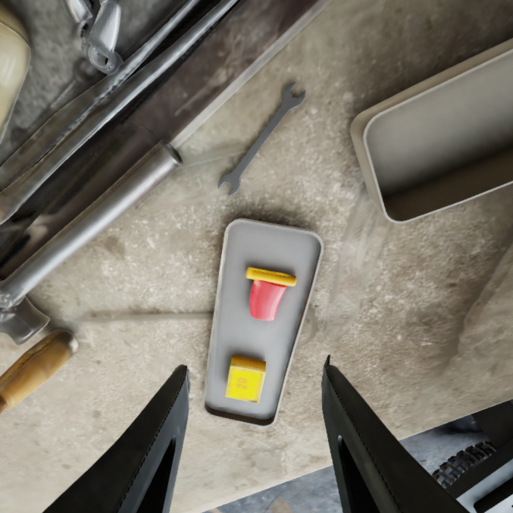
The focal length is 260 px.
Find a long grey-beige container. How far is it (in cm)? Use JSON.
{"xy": [413, 158], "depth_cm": 19.4}
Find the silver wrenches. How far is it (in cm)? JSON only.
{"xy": [104, 20], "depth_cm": 17.6}
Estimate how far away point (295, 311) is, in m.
0.245
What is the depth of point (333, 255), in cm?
23.0
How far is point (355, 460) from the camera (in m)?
0.063
